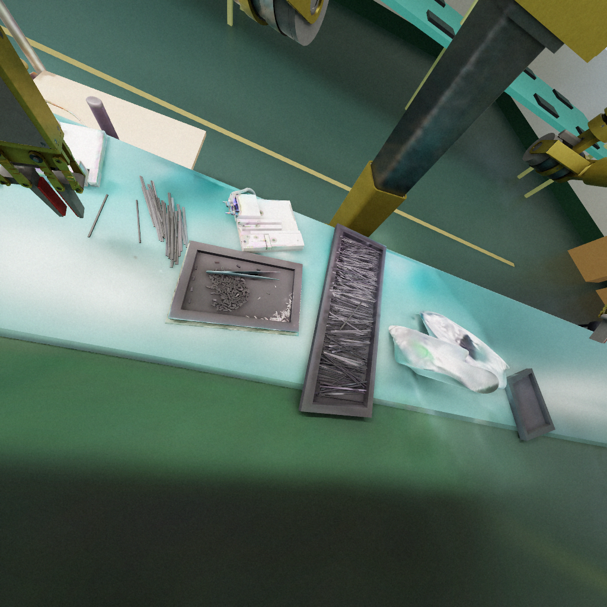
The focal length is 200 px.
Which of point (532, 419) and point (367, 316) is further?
point (532, 419)

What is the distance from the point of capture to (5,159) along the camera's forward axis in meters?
0.25

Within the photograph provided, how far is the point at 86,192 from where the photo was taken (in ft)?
1.35

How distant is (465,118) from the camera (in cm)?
49.9

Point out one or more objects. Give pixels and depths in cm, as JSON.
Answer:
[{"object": "long dark grey tray", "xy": [318, 404], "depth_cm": 40.6}, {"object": "bag", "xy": [421, 354], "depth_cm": 44.6}]

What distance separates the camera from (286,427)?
1.290 ft

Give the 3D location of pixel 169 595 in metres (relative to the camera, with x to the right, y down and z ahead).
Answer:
(-0.185, 0.401, 0.280)

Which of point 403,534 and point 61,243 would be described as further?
point 403,534

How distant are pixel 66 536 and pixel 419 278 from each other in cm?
87.4

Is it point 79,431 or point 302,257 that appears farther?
point 302,257

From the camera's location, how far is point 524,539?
0.48m

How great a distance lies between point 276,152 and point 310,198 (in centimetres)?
52.6

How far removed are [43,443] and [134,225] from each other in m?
0.38

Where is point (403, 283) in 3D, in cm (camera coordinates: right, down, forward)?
(30.6, -6.2, 62.1)

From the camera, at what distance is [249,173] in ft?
5.20

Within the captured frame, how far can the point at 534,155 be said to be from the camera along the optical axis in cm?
61.1

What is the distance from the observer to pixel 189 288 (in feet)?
1.35

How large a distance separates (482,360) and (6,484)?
36.53 inches
